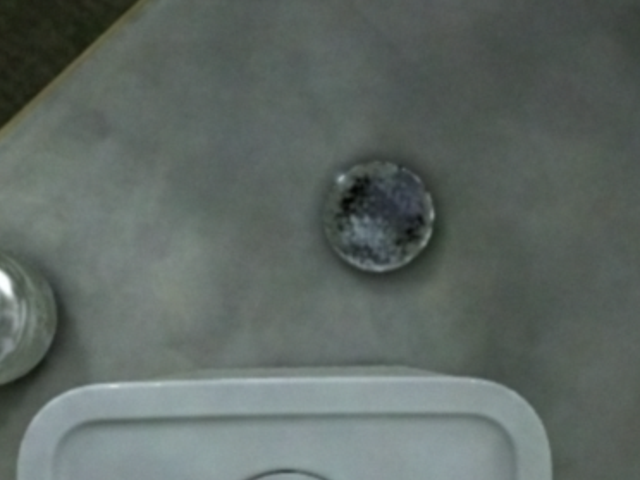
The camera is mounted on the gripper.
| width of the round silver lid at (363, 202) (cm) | 6.3 |
